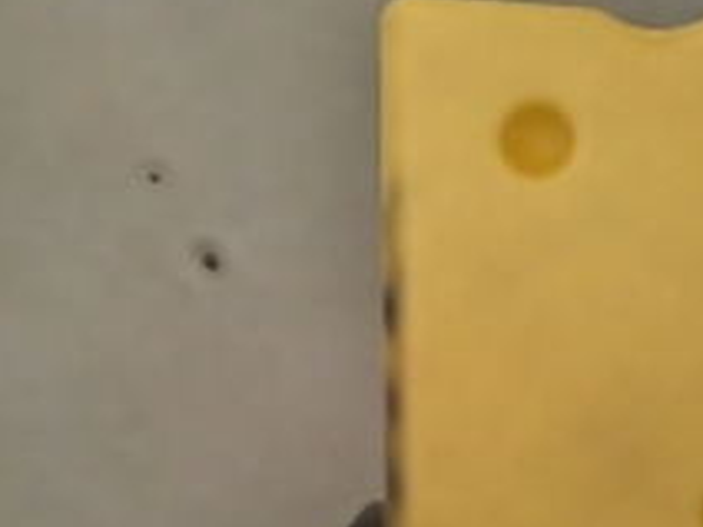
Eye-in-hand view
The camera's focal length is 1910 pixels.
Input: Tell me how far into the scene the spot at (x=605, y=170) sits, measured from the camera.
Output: about 14.0 centimetres
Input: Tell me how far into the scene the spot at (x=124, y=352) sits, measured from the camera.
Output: about 19.2 centimetres
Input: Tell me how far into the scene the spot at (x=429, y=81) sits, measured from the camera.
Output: about 14.1 centimetres
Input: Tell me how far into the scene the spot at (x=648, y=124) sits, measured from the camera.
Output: about 14.0 centimetres
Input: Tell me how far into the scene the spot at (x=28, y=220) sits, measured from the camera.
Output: about 18.3 centimetres
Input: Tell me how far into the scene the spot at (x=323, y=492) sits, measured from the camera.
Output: about 20.2 centimetres
